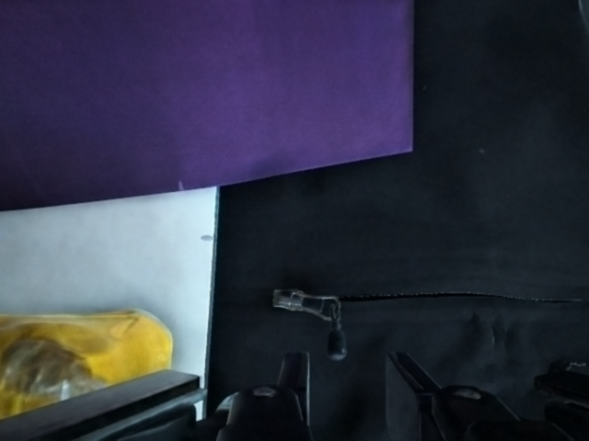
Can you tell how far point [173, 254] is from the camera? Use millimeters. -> 163mm
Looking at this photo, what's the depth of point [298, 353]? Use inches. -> 4.5in
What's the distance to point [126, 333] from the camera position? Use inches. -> 5.2in
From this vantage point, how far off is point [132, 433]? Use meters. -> 0.060m
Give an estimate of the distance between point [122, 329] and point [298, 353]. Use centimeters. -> 6.2cm
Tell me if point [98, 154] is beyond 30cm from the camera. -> Nope
